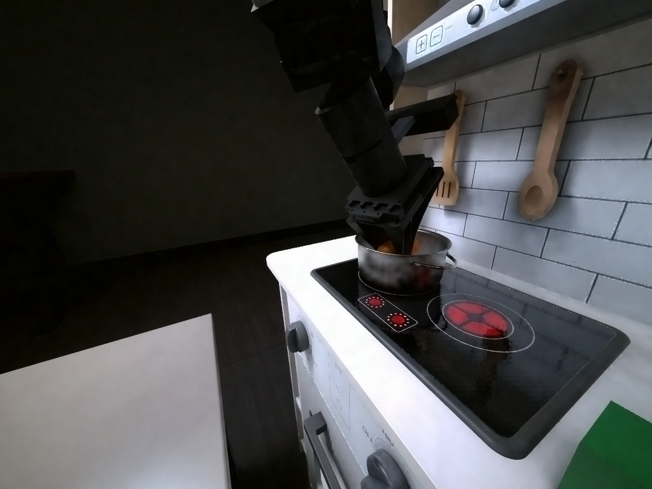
Measured point to point, the silver pot @ (384,264) and the oven door handle @ (319,421) are 9 inches apart.
The z-distance from the camera to the silver pot @ (384,264) is 11 inches.
The wooden spoon @ (537,197) sits 10 inches from the camera.
